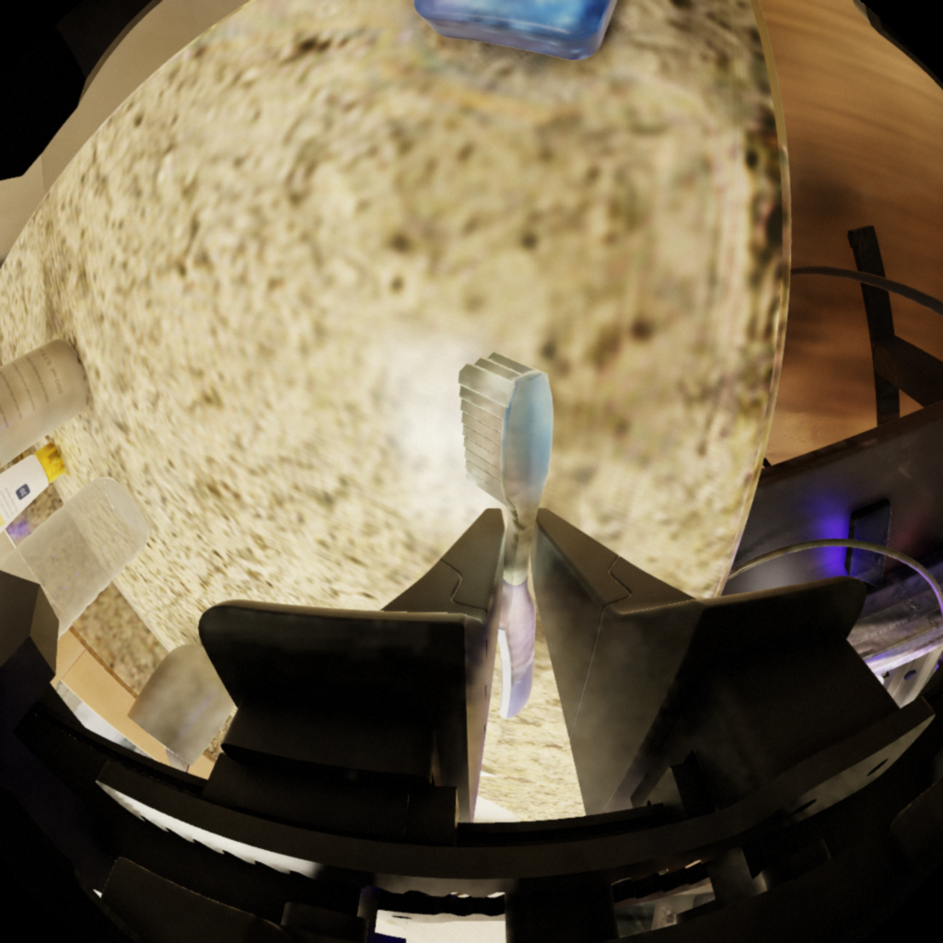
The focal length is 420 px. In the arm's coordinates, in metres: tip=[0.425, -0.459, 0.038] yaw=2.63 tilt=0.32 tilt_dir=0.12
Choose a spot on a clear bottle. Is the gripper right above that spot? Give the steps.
Clear bottle: pixel (77, 533)
Where the gripper would land: (525, 478)
Gap right in the image ≈ -0.251 m
Gap up in the image ≈ -0.051 m
Image right, in the arm's axes = (cos(yaw), sin(yaw)) = (cos(2.63), sin(2.63)) = (-0.872, 0.490)
Image up, in the arm's axes = (-sin(yaw), cos(yaw)) = (-0.490, -0.872)
Move = gap right × image right + gap up × image up = -0.251 × (-0.872, 0.490) + (-0.051) × (-0.490, -0.872) = (0.244, -0.079) m
Target = tip + move = (0.425, -0.459) + (0.244, -0.079) = (0.669, -0.538) m
Distance to move = √(0.244² + (-0.079)²) = 0.256 m
Lined up (within 0.02 m)? 0.256 ≥ 0.02, so no
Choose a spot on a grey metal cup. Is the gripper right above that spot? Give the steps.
Grey metal cup: pixel (184, 721)
Where the gripper would land: (525, 478)
Gap right in the image ≈ -0.263 m
Gap up in the image ≈ -0.255 m
Image right, in the arm's axes = (cos(yaw), sin(yaw)) = (cos(2.63), sin(2.63)) = (-0.872, 0.490)
Image up, in the arm's axes = (-sin(yaw), cos(yaw)) = (-0.490, -0.872)
Move = gap right × image right + gap up × image up = -0.263 × (-0.872, 0.490) + (-0.255) × (-0.490, -0.872) = (0.354, 0.093) m
Target = tip + move = (0.425, -0.459) + (0.354, 0.093) = (0.779, -0.366) m
Distance to move = √(0.354² + 0.093²) = 0.366 m
Lined up (within 0.02 m)? 0.366 ≥ 0.02, so no
